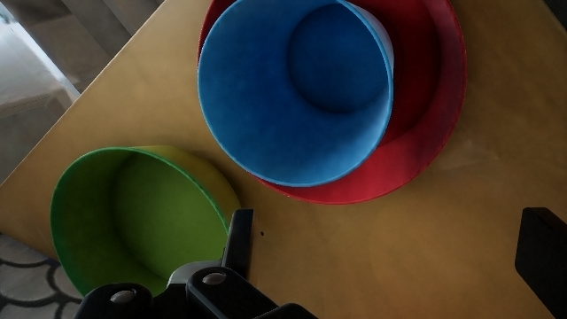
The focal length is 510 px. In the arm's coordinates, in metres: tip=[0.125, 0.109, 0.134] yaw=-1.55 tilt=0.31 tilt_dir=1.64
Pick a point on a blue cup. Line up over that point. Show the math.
Blue cup: at (292, 115)
Spot straight below the gripper: (409, 134)
Offset right in the image ≈ -0.056 m
Offset up in the image ≈ 0.011 m
Image right, in the arm's axes = (cos(yaw), sin(yaw)) = (cos(-1.55), sin(-1.55)) = (0.021, -1.000)
Image up, in the arm's axes = (-sin(yaw), cos(yaw)) = (1.000, 0.021)
Move = offset right × image right + offset up × image up = -0.056 × (0.021, -1.000) + 0.011 × (1.000, 0.021) = (0.010, 0.056) m
Target = tip + move = (0.125, 0.109) + (0.010, 0.056) = (0.135, 0.165) m
Length of the move = √(0.010² + 0.056²) = 0.057 m
Lined up to begin with (within 0.02 m)? 0.057 ≥ 0.02, so no
